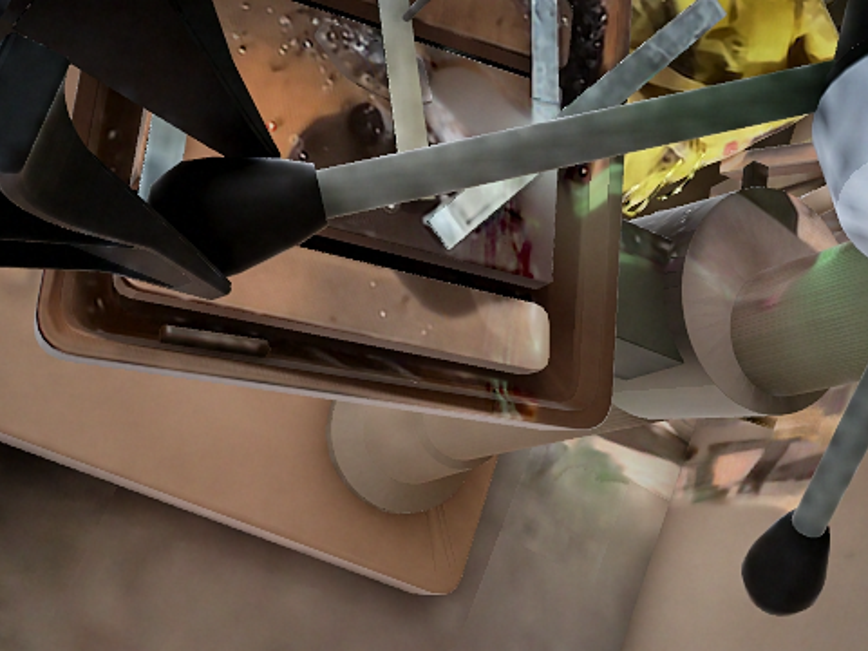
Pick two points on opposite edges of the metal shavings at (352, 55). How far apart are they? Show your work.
True size ≈ 4.6 cm
Edge pixels: (314, 36), (386, 72)
Size in the image = √((386 − 314)² + (72 − 36)²) = 80 px
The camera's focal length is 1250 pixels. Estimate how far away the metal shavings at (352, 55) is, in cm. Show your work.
Distance = focal length × true size / size in the image = 1250 × 4.6 / 80 = 71.9 cm
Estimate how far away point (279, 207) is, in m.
0.30
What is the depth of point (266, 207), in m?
0.30
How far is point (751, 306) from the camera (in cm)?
86.4
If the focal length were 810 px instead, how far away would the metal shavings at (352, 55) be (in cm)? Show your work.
Distance = focal length × true size / size in the image = 810 × 4.6 / 80 = 46.6 cm
